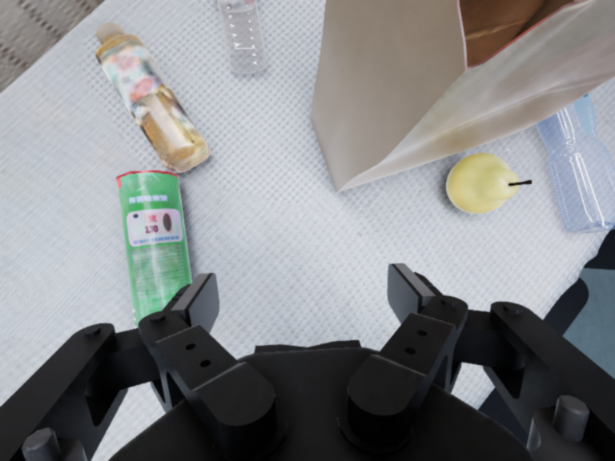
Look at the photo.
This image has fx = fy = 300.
Work out how far the clear bottle near (242, 28) is from the camera's viewpoint. Reply in plain English.
Roughly 35 cm from the viewpoint.

Need depth of the yellow pear near (489, 184) from the camera. Reply in plain English.
Around 34 cm.

If I'm looking through this camera, how far away is the amber tea bottle near (126, 67)? Reply in plain English.
Approximately 33 cm.

